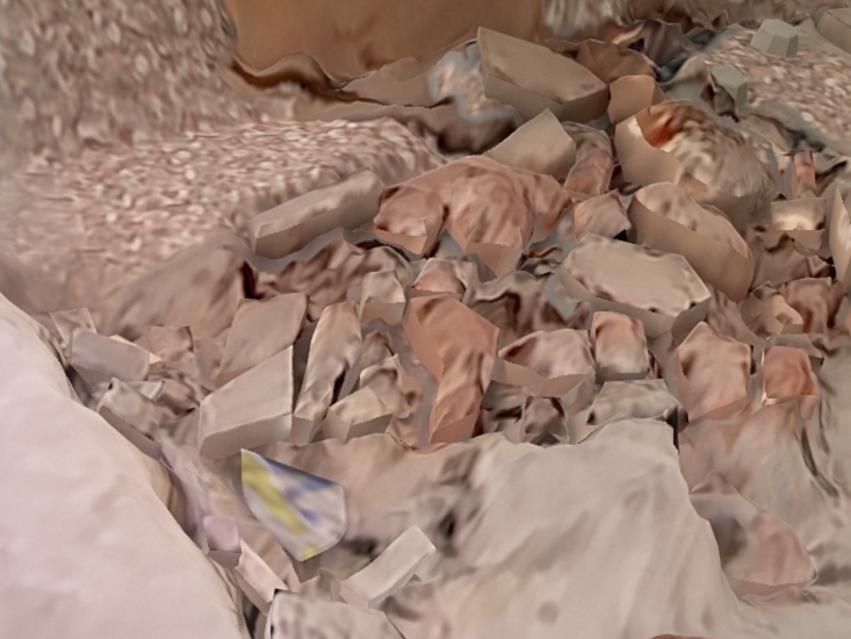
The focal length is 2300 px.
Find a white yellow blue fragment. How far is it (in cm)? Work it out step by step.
Location: (310, 517)
Endpoints: (243, 495), (344, 531)
Apparent span = sqrt((344 - 243)^2 + (531 - 495)^2) = 107 px
Real span ≈ 3.6 cm
Distance = focal length * real span / apparent span = 2300 * 3.6 / 107 = 77.4 cm
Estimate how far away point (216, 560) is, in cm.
74.5
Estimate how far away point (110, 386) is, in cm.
78.0
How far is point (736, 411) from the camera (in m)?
0.871
